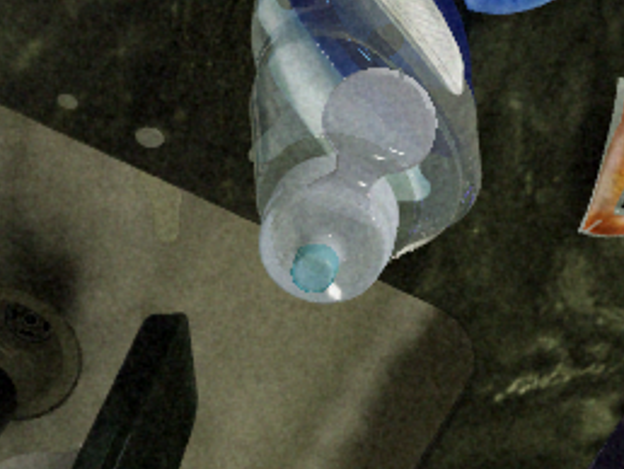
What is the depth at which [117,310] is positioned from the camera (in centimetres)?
66.2

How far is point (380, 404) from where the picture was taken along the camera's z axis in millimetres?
635

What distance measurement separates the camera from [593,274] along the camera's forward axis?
0.44 meters

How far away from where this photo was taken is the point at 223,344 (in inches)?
25.96

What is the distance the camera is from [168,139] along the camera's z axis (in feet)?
1.43

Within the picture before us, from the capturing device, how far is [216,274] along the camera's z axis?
63.5cm

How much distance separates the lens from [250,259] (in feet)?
2.05

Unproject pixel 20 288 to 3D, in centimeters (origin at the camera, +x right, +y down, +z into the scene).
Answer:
(-21.0, 3.6, 66.8)

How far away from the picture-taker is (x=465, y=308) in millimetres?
455

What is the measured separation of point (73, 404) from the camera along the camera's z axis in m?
0.70
